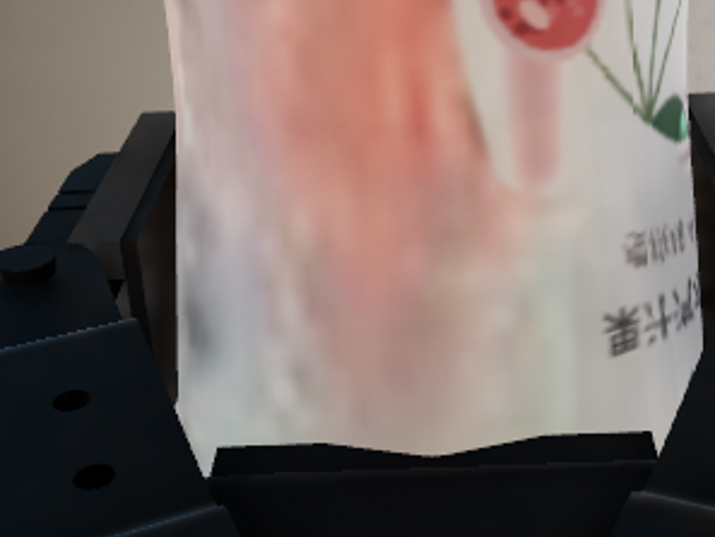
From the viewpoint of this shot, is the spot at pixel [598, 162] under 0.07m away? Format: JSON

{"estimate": false}

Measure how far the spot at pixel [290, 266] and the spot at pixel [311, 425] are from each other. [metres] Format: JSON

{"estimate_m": 0.015}

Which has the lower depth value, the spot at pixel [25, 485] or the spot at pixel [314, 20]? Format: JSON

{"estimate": "spot at pixel [25, 485]"}

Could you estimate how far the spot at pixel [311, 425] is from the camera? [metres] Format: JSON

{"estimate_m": 0.123}

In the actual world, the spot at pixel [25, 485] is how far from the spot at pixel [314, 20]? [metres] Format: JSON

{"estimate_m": 0.053}

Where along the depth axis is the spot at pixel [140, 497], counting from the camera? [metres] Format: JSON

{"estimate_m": 0.078}

